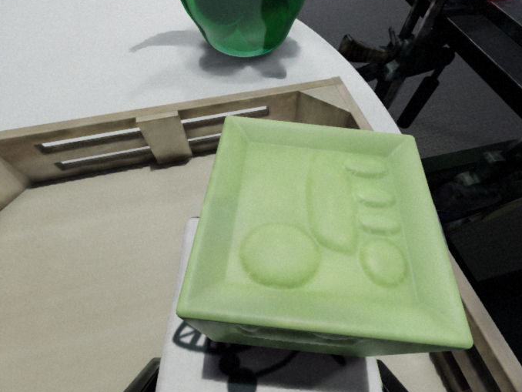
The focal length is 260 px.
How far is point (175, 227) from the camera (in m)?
0.197
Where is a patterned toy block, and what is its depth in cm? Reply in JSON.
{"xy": [245, 380], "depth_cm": 8.6}
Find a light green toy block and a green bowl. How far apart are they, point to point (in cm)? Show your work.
Light green toy block: pixel (351, 247), depth ≈ 5.6 cm
Green bowl: pixel (223, 25), depth ≈ 25.2 cm
Gap in the image plane ≈ 19.7 cm
Depth gap = 25.2 - 5.6 = 19.6 cm
Distance = √(gap in the image plane² + depth gap²) = √(19.7² + 19.6²) = 27.8 cm
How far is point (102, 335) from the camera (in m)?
0.161
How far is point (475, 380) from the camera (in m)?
0.131
